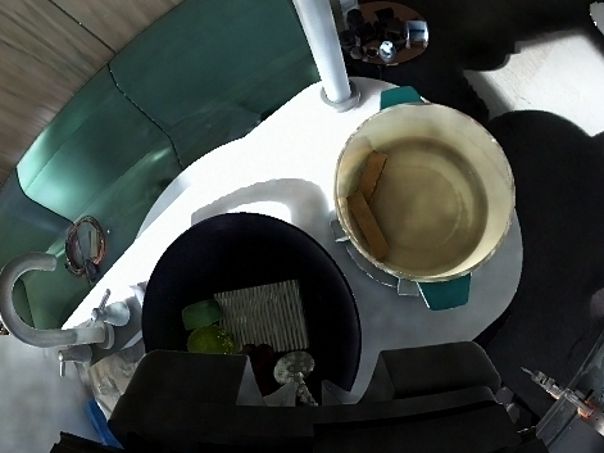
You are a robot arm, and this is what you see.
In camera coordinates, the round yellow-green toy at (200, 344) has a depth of 23 centimetres.
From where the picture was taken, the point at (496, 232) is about 19 centimetres away.
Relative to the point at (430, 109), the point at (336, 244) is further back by 8 centimetres.
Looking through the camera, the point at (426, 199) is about 24 centimetres away.
